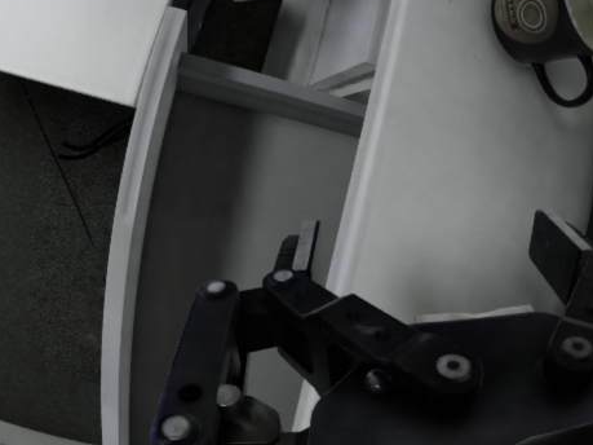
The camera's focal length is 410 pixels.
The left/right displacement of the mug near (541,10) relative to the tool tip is 11.6 centimetres to the right.
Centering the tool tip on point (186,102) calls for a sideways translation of 21.5 centimetres to the left.
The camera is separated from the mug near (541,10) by 27.5 centimetres.
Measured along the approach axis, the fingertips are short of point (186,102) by 27.0 centimetres.
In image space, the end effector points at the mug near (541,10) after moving up.
